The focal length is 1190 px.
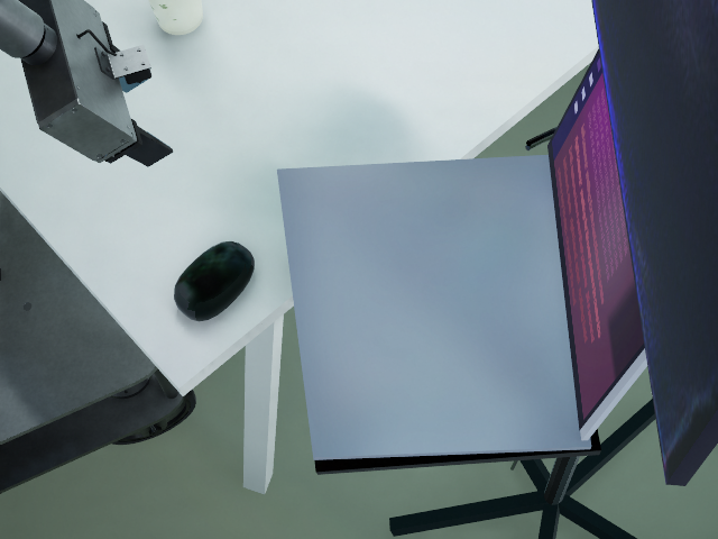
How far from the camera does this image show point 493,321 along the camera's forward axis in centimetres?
117.4

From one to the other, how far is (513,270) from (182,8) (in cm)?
54.8

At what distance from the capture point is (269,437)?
1807 millimetres

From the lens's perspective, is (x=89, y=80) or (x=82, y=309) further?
(x=82, y=309)

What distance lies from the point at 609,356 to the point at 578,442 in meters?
0.119

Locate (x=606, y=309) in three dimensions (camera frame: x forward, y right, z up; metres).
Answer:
(1.048, 0.219, -0.035)

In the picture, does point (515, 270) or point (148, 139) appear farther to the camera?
point (515, 270)

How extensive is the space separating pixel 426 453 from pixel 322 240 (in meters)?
0.252

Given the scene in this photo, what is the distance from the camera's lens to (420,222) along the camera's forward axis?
1233mm

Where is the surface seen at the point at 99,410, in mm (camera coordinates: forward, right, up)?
(1778, -389, -211)

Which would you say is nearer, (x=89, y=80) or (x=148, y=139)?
(x=89, y=80)

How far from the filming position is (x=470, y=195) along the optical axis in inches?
49.11

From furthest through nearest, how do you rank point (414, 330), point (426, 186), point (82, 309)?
point (82, 309) > point (426, 186) > point (414, 330)

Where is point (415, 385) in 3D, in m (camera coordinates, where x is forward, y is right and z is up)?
(1.152, 0.055, -0.113)

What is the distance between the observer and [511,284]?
119.4 cm

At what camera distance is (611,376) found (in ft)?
3.369

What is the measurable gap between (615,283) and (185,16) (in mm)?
696

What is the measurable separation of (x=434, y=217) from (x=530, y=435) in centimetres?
25.4

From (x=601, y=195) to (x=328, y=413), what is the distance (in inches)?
13.09

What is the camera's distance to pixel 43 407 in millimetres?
1612

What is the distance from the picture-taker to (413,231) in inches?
48.34

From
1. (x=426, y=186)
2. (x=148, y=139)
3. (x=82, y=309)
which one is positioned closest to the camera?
(x=148, y=139)

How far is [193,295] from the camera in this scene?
1293 mm
